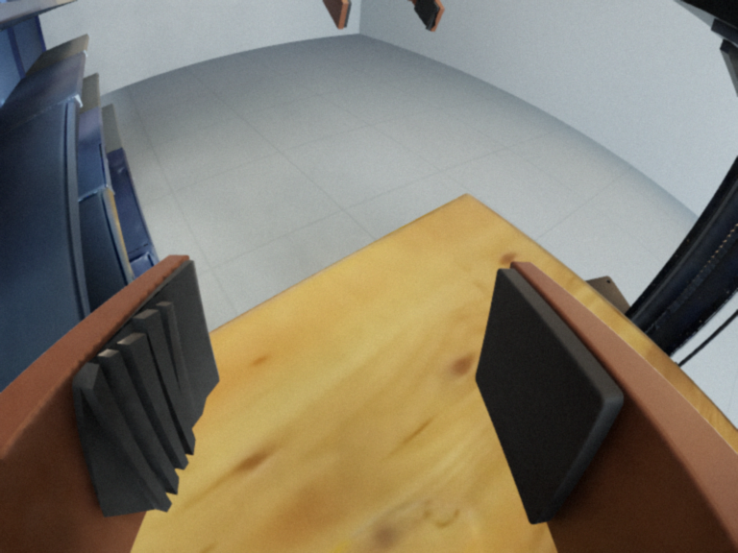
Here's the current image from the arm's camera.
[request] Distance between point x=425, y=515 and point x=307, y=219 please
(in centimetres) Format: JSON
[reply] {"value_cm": 140.2}
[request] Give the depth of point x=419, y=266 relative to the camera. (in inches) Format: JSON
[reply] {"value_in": 10.5}
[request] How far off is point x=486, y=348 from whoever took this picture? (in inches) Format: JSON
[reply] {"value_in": 2.6}
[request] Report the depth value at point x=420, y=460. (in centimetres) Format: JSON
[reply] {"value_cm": 17.6}
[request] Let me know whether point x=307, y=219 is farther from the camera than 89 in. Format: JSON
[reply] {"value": false}
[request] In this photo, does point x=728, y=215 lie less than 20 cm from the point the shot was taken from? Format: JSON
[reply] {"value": false}
